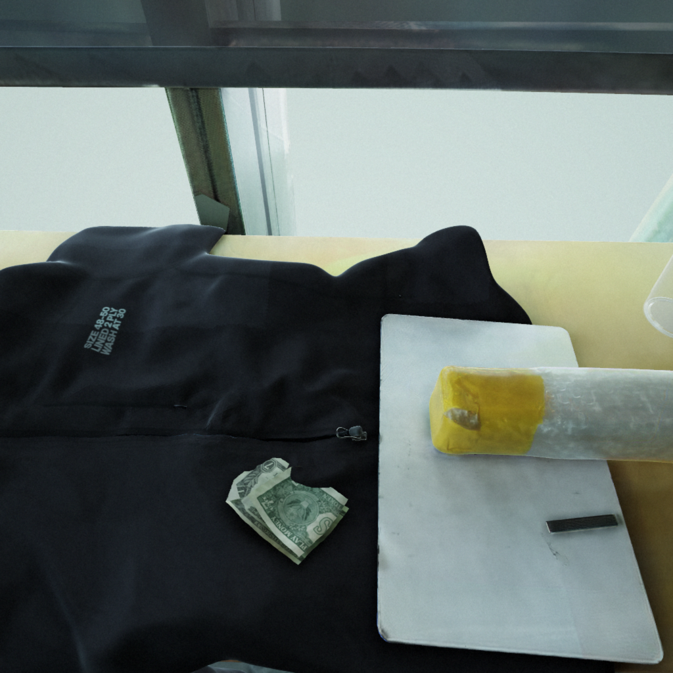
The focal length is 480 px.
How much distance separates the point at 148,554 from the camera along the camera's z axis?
14.12 inches

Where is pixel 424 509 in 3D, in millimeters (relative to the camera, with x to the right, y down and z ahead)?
(71, 140, 385)

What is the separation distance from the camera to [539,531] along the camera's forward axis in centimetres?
37.7

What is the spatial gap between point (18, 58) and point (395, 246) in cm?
45.8

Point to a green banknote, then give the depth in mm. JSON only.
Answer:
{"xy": [280, 512], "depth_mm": 376}

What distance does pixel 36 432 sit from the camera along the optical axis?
1.429 ft

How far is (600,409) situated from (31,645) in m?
0.453

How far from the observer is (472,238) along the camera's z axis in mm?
512

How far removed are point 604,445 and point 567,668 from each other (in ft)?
0.527

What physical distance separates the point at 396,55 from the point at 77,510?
1.685 ft

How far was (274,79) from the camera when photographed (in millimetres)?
506

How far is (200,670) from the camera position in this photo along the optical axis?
1.633ft

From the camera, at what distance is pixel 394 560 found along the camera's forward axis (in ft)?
1.181

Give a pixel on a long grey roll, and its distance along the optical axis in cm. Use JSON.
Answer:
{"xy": [604, 423], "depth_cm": 37.3}

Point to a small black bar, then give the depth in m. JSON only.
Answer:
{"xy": [583, 525], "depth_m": 0.377}

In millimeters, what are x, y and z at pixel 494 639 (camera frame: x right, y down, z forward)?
(110, 210, 331)

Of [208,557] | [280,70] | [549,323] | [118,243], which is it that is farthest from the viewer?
[118,243]

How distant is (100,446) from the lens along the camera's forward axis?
431 mm

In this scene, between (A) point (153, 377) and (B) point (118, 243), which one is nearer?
(A) point (153, 377)

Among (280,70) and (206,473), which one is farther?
(280,70)
